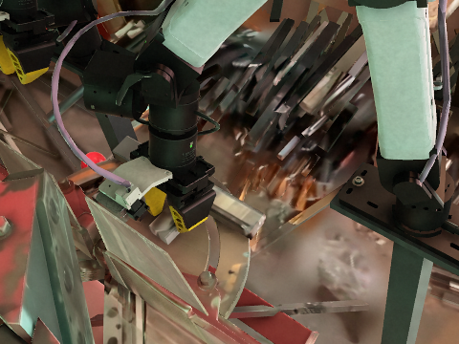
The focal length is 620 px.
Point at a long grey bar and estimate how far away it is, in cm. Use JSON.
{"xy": [244, 219], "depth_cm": 79.2}
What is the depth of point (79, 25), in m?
0.998
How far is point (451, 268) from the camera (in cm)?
72.3
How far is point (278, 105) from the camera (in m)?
1.713
